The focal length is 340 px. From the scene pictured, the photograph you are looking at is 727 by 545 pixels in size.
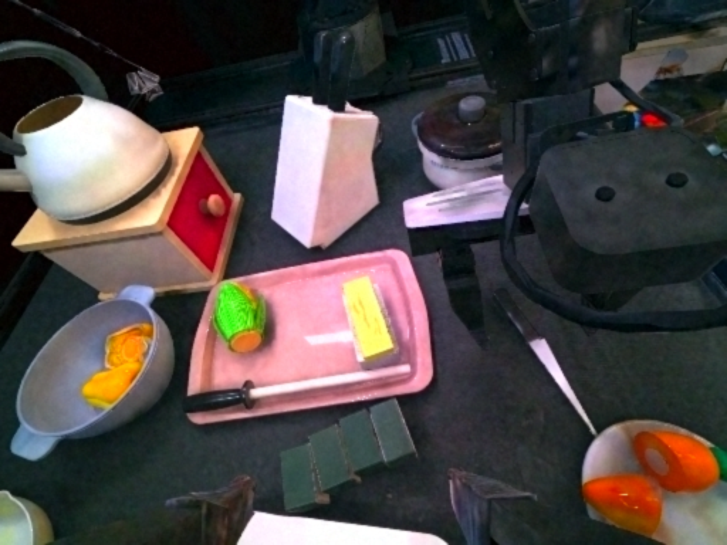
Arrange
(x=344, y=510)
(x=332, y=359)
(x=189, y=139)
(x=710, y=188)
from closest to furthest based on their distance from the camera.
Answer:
(x=710, y=188), (x=344, y=510), (x=332, y=359), (x=189, y=139)

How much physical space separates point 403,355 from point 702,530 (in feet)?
0.69

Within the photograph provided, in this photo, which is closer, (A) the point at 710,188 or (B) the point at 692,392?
(A) the point at 710,188

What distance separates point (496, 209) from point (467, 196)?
0.111ft

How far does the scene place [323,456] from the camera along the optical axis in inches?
9.24

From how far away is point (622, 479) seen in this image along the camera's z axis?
20.6 cm

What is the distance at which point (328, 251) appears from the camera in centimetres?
38.9

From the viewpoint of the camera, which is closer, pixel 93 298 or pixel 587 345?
pixel 587 345

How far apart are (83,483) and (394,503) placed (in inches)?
10.39

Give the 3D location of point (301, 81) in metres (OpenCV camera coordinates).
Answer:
(-0.100, -0.310, 0.557)

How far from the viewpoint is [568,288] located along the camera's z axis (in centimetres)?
11.7

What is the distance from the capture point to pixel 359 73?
20.55 inches

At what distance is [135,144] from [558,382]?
40.5 centimetres

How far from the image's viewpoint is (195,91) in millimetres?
699

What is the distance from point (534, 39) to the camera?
0.14 m

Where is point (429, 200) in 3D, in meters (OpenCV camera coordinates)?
(0.041, -0.044, 0.212)

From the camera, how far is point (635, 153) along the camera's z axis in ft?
0.36
